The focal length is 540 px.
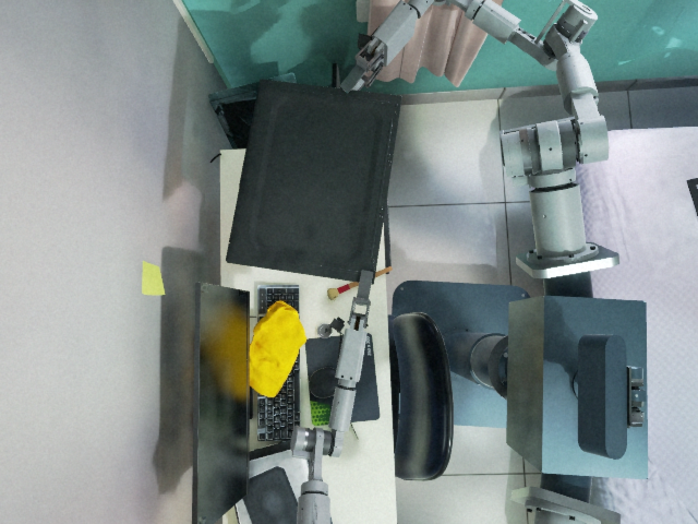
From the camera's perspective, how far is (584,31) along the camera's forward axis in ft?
3.584

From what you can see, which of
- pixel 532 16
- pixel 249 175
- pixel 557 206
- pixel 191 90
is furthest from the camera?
pixel 532 16

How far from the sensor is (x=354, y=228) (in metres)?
1.097

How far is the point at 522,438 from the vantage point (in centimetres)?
93.5

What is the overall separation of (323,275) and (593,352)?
53.9 cm

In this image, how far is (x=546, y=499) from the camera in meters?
0.847

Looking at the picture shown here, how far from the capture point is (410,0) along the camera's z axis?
1.128 metres

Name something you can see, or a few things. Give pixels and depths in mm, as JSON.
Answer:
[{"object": "black desk monitor", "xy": [225, 404], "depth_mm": 1303}, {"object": "black side panel", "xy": [333, 182], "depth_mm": 1114}, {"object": "yellow cloth", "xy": [276, 332], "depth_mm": 1526}, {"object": "yellow sticky note", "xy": [152, 283], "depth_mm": 1268}]

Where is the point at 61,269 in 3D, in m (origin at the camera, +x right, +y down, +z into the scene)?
(-0.483, 0.012, 0.910)

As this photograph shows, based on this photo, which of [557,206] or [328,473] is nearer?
[557,206]

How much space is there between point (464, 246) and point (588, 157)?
1468mm

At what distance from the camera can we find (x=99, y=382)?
1.025 m

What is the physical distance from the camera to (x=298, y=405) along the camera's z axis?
60.23 inches

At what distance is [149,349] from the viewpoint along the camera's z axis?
1.266 meters

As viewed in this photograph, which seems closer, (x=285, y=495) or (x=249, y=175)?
(x=249, y=175)

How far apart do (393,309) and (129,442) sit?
1.133m

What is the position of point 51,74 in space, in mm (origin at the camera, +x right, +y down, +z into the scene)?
(-495, -312, 902)

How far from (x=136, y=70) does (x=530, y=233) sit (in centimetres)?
170.6
